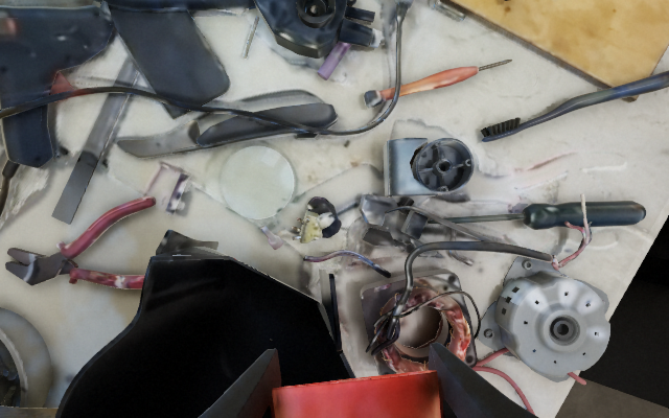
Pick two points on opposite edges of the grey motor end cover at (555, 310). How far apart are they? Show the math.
Physical span: about 7.2 cm
Endpoints: (526, 365), (573, 279)
Span in pixels = sqrt((573 - 526)^2 + (365 - 279)^2) = 98 px
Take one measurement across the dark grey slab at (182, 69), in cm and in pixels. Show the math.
Physical span: about 8.8 cm
Endpoints: (145, 9), (204, 104)
Span in pixels = sqrt((204 - 145)^2 + (104 - 9)^2) = 112 px
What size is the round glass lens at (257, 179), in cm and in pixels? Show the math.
Physical span: about 6.0 cm
Endpoints: (257, 146), (257, 219)
Span in pixels = 219 - 146 = 73 px
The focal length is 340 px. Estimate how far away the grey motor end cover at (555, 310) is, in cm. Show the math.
Distance from the camera = focal length * physical span / span in pixels = 340 * 7.2 / 98 = 25.0 cm
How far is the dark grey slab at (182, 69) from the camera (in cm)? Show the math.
Distance from the camera = focal length * physical span / span in pixels = 340 * 8.8 / 112 = 26.7 cm
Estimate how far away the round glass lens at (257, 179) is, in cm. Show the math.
Distance from the camera = focal length * physical span / span in pixels = 340 * 6.0 / 73 = 27.9 cm
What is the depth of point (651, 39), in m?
0.266
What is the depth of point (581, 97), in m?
0.259
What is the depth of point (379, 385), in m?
0.079
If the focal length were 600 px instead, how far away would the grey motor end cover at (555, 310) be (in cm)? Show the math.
Distance from the camera = focal length * physical span / span in pixels = 600 * 7.2 / 98 = 44.1 cm
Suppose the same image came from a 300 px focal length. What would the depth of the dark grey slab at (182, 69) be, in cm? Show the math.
Distance from the camera = focal length * physical span / span in pixels = 300 * 8.8 / 112 = 23.6 cm
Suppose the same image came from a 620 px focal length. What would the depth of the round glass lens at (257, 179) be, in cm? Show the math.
Distance from the camera = focal length * physical span / span in pixels = 620 * 6.0 / 73 = 51.0 cm
